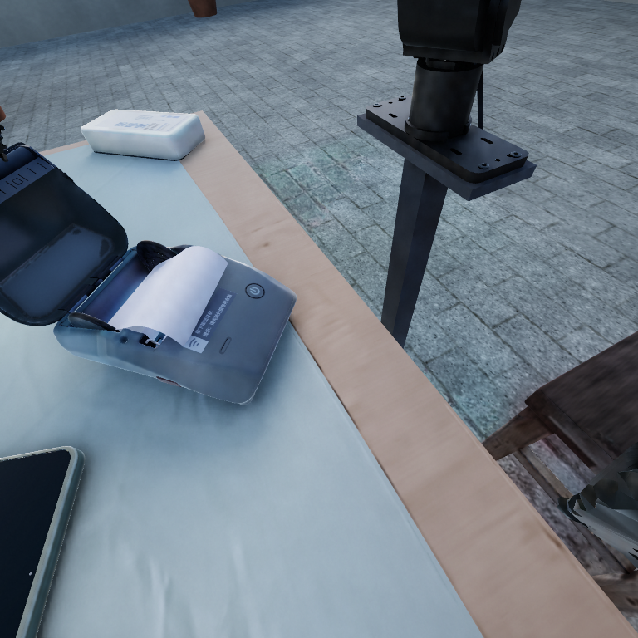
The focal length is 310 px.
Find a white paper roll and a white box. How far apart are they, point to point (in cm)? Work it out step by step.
White paper roll: at (179, 282), depth ≈ 16.6 cm
White box: at (162, 127), depth ≈ 37.2 cm
Gap across the image ≈ 24.0 cm
Depth gap = 37.2 - 16.6 = 20.6 cm
Straight-line distance = √(gap across the image² + depth gap²) = √(24.0² + 20.6²) = 31.6 cm
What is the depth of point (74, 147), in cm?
42.7
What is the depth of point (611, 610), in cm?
12.0
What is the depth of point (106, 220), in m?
0.208
